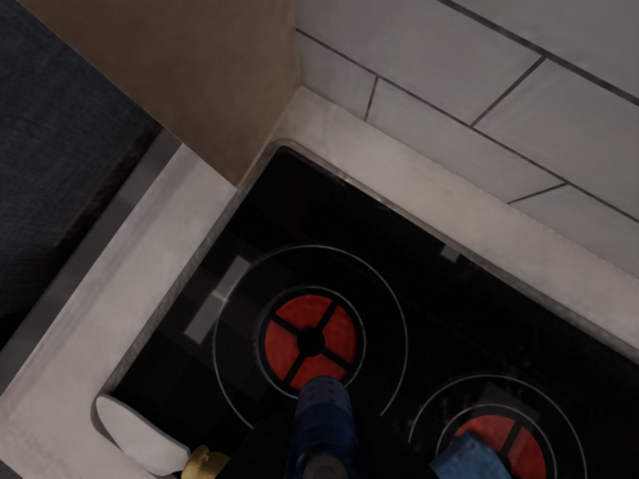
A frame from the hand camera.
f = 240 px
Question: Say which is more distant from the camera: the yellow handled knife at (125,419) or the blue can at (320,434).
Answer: the yellow handled knife

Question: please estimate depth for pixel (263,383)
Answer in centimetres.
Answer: about 12.8 cm

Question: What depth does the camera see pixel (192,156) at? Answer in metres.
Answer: about 0.148 m

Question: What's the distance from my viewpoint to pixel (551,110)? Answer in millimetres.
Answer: about 83 mm

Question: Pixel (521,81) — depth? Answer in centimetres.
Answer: about 8.0 cm

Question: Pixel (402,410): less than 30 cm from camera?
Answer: yes

